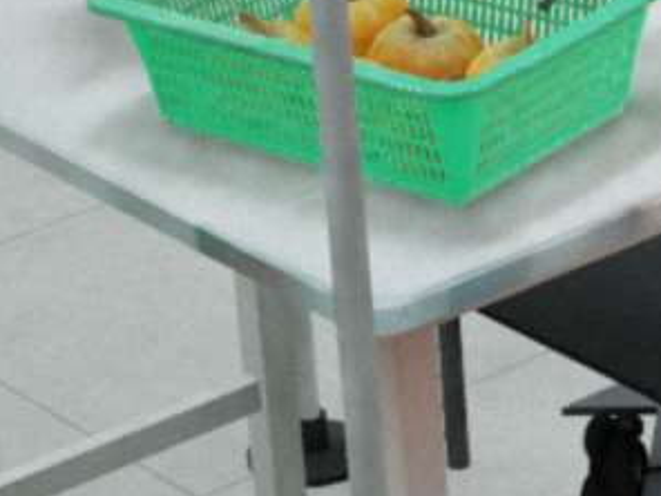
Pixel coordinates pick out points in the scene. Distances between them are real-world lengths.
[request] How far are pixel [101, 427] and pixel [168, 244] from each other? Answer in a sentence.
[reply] The distance from pixel [101, 427] to pixel [168, 244] is 0.40m.
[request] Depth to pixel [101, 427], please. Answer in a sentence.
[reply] Pixel [101, 427] lies at roughly 4.41m from the camera.
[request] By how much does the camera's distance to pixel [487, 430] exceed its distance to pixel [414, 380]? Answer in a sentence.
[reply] Behind pixel [414, 380], at a greater camera distance, sits pixel [487, 430], by 1.33m.
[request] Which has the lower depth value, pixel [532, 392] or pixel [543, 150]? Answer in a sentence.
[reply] In the depth comparison of pixel [532, 392] and pixel [543, 150], the closer one is pixel [543, 150].
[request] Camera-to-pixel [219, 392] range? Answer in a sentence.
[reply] Pixel [219, 392] appears at a camera distance of 4.07m.
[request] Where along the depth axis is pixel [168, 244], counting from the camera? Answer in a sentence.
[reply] Looking through the camera, pixel [168, 244] is about 4.77m away.
